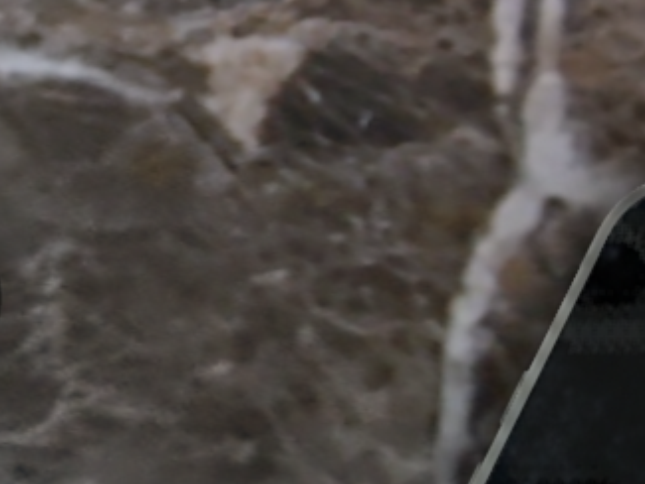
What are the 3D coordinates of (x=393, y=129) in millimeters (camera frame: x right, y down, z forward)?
(9, -14, 160)

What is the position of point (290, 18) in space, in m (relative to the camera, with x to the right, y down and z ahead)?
(-0.004, -0.029, 0.164)

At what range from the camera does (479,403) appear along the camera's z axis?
0.154 m

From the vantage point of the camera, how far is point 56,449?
0.539ft

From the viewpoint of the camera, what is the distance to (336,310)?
0.159 metres

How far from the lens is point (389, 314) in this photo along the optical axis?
0.158 m

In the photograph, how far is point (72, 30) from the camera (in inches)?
6.65

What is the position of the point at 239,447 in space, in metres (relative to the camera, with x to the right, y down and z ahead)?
(-0.010, 0.025, 0.160)

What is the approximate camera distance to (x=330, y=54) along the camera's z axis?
0.162 meters

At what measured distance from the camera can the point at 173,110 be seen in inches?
6.51

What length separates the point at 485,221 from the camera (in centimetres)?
15.6

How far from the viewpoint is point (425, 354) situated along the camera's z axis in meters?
0.156
